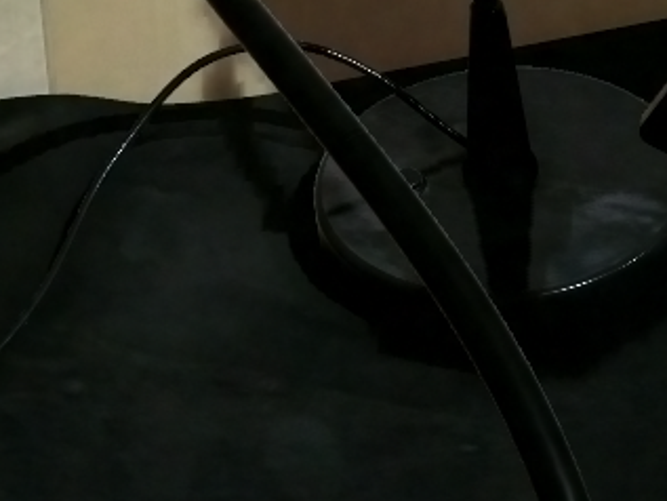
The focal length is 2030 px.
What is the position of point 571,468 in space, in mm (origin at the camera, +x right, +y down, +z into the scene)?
(34, 31, 295)

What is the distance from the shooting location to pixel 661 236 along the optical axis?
0.613m

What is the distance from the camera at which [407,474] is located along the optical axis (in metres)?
0.580

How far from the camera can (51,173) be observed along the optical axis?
0.678m

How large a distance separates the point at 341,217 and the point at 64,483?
128 millimetres

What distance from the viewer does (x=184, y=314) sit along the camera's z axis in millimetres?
634

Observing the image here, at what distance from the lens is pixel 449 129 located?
2.136 ft

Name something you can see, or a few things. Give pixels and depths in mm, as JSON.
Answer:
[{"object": "black gooseneck desk lamp", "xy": [537, 266], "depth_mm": 608}]

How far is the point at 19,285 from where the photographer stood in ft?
2.076

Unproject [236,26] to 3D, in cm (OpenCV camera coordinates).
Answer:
(-1.6, -3.8, 33.9)

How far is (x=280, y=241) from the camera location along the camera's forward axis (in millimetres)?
664

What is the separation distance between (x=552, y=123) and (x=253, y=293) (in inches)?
4.42

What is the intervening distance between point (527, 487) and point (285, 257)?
0.420 feet

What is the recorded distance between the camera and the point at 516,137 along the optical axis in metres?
0.626
